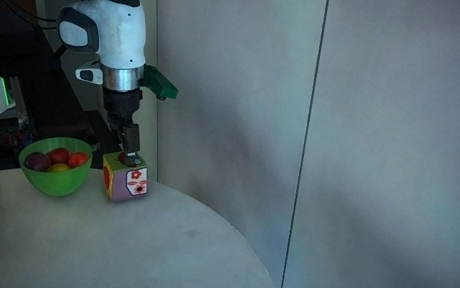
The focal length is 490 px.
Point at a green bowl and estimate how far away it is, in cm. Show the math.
Position in the image: (48, 183)
Endpoints: (21, 167), (89, 167)
Size in the image = 89 - 21 = 68 px
Actual size ≈ 13.8 cm
Distance = focal length × actual size / size in the image = 490 × 13.8 / 68 = 99.4 cm
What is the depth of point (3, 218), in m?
0.99
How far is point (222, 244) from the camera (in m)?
0.97
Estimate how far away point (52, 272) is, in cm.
87.2
